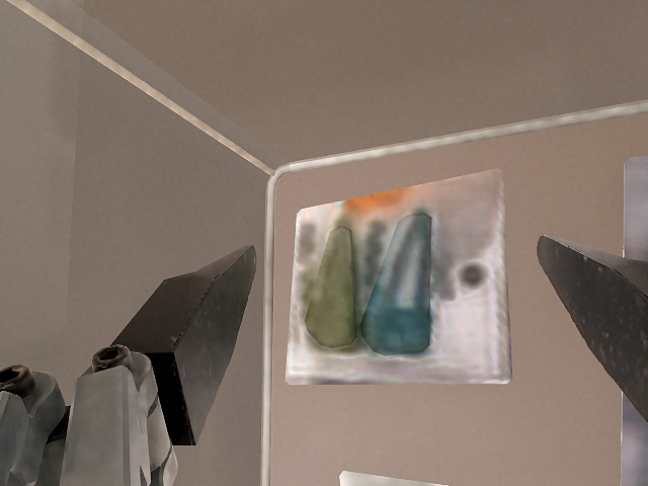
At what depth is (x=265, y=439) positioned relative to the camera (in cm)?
15.2

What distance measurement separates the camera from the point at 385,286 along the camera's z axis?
138 mm

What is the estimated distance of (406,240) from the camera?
0.448 ft

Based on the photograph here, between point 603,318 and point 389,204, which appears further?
point 389,204

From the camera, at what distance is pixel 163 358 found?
73 millimetres

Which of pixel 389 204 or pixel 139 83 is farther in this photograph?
pixel 389 204

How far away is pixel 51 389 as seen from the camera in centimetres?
6.4

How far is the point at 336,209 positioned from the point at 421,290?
0.131ft

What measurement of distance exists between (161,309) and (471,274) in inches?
3.40

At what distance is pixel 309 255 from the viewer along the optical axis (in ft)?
0.50

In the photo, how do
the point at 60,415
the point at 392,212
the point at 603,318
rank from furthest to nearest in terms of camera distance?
the point at 392,212, the point at 603,318, the point at 60,415

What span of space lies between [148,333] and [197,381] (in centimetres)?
1.3

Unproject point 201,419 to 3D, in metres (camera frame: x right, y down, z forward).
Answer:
(-0.023, 0.033, 0.084)

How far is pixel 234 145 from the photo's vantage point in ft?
0.48

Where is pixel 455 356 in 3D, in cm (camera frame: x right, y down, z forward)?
(3.8, 3.3, 12.9)

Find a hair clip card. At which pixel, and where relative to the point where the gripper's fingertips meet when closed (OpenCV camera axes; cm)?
(424, 253), offset (1.0, 0.3, 0.1)

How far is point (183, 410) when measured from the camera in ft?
0.25

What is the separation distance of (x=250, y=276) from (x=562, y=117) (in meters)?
0.10
